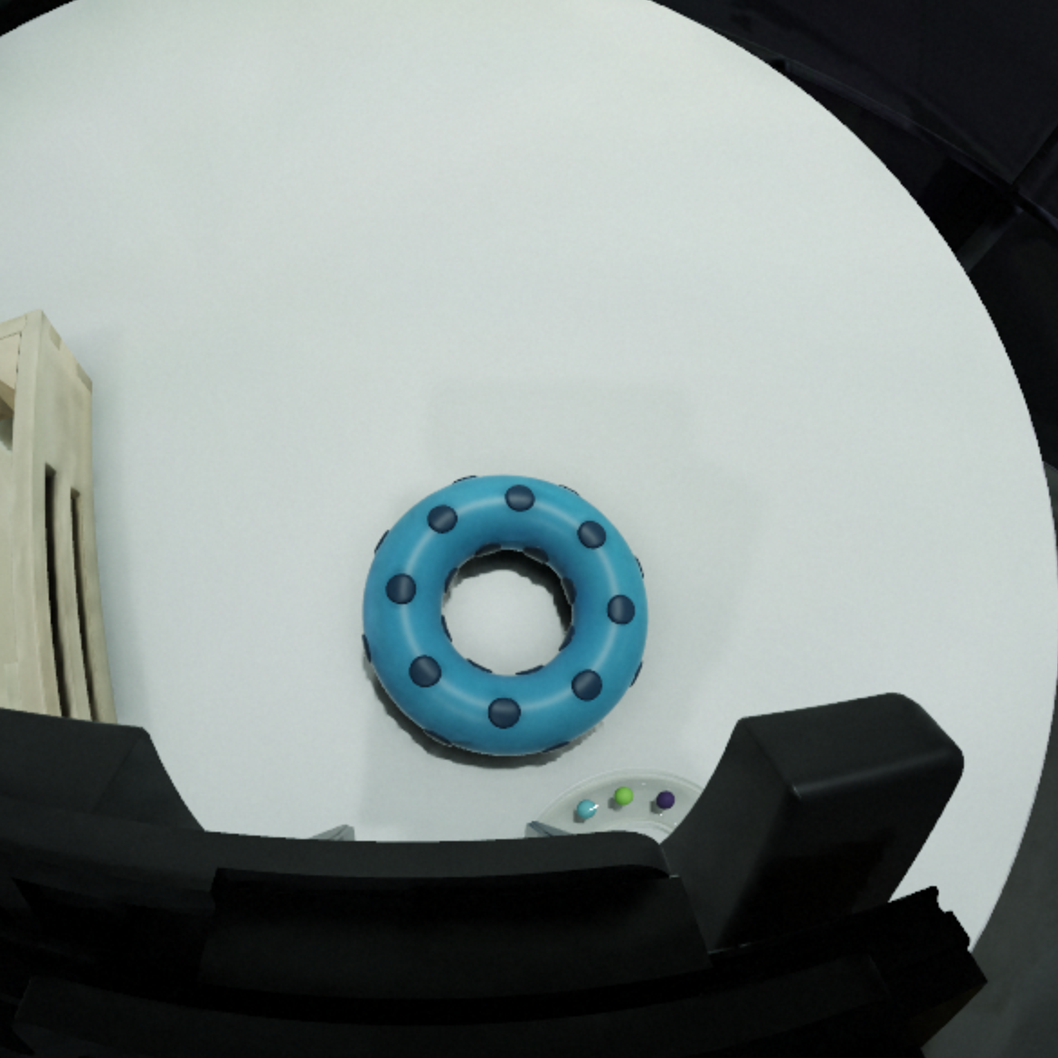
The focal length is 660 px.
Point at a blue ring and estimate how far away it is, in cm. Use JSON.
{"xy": [579, 552], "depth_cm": 21.8}
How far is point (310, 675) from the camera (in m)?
0.220
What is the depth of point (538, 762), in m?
0.212
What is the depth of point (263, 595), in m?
0.231
